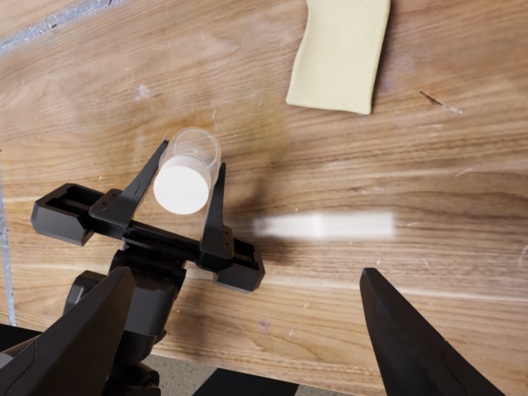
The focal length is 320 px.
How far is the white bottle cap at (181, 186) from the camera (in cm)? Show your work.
Physical size ≈ 4.1 cm
Endpoints: (173, 212), (192, 157)
Size in pixels = √((192 - 173)² + (212 - 157)²) = 58 px
Distance from the camera = focal length · physical size / size in pixels = 320 · 4.1 / 58 = 22.6 cm
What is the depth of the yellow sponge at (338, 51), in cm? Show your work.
Physical size ≈ 7.3 cm
Endpoints: (300, 44), (379, 59)
Size in pixels = √((379 - 300)² + (59 - 44)²) = 80 px
Distance from the camera = focal length · physical size / size in pixels = 320 · 7.3 / 80 = 29.2 cm
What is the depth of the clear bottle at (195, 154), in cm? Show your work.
Physical size ≈ 4.1 cm
Endpoints: (167, 145), (220, 163)
Size in pixels = √((220 - 167)² + (163 - 145)²) = 56 px
Distance from the camera = focal length · physical size / size in pixels = 320 · 4.1 / 56 = 23.4 cm
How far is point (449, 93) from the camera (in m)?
0.265
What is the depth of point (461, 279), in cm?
27.2
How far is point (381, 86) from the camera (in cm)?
28.5
